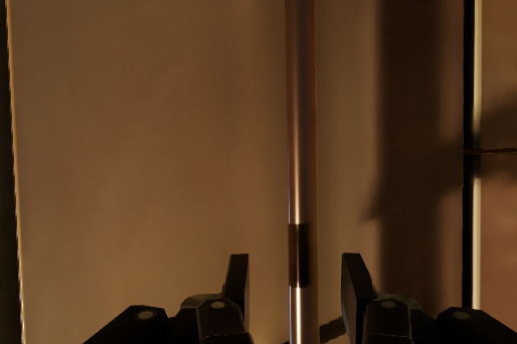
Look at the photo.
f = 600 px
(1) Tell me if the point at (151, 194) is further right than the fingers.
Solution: no
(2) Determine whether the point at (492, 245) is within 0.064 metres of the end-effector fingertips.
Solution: no
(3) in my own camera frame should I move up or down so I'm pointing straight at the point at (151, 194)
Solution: up
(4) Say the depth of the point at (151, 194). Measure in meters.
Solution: 0.226
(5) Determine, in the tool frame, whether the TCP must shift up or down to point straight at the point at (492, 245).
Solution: down
